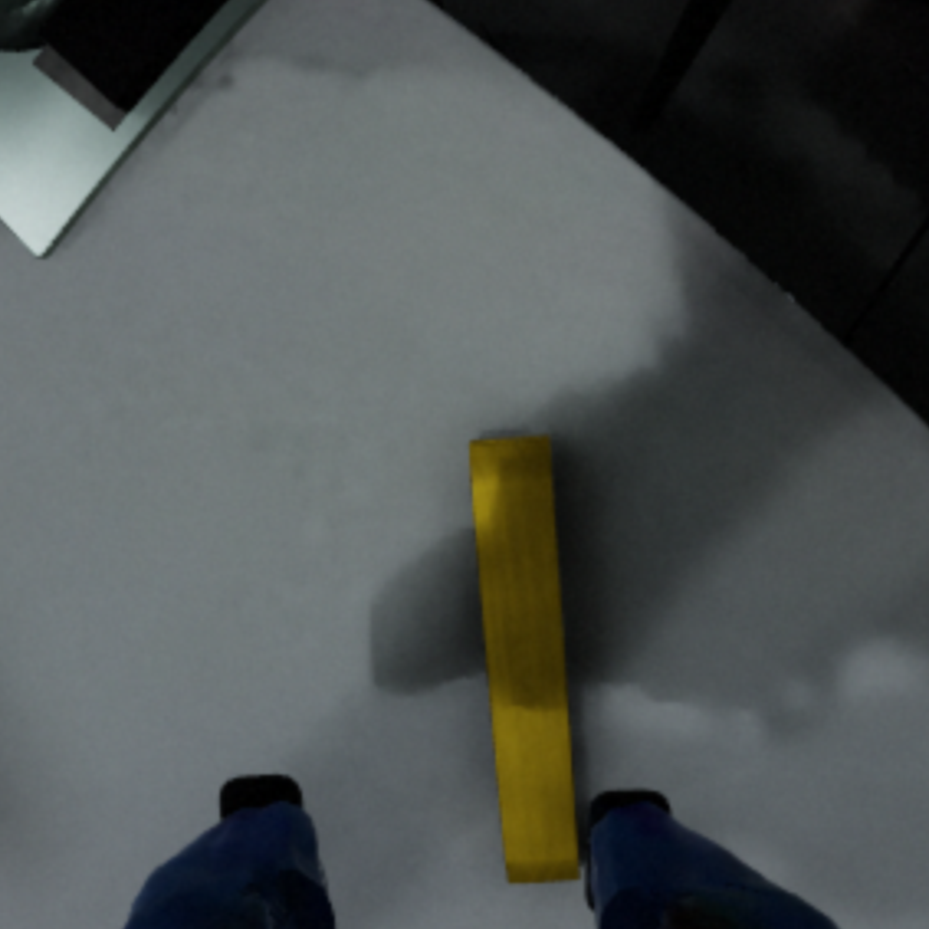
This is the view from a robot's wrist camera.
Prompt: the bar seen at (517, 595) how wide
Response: 1.3 centimetres.

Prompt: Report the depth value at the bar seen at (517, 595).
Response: 15.0 centimetres.

